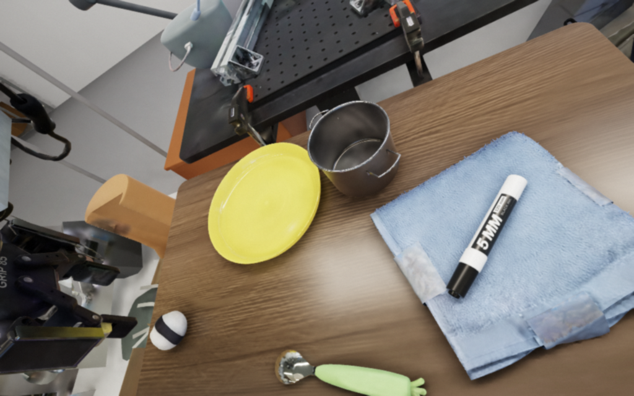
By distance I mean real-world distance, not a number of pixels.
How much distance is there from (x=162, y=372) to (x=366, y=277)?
0.952 feet

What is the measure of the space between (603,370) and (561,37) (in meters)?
0.342

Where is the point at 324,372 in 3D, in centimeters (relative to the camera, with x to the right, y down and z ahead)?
(0.7, 16.2, 26.7)

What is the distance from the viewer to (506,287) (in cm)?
22.8

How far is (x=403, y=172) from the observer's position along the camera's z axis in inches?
13.46

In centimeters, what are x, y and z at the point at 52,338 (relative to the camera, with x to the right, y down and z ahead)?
(-18.8, 9.9, 20.4)

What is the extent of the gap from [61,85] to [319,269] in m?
1.494

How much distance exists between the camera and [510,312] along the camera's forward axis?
222 mm

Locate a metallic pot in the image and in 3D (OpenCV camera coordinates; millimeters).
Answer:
[342,146], at (34, -69, 390)

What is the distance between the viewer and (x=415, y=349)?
0.843 ft

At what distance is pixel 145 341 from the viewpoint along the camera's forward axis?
51.81 inches

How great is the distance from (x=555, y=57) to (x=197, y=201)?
52.7 centimetres

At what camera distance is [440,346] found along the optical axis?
250 mm

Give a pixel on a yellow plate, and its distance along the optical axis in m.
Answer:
(270, 195), 0.412 m

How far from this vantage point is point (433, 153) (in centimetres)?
33.5

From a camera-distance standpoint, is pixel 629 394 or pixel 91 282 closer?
pixel 629 394

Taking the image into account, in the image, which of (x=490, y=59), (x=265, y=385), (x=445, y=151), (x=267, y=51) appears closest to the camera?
(x=265, y=385)

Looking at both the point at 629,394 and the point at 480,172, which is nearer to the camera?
the point at 629,394

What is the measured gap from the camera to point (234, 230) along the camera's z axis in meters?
0.414
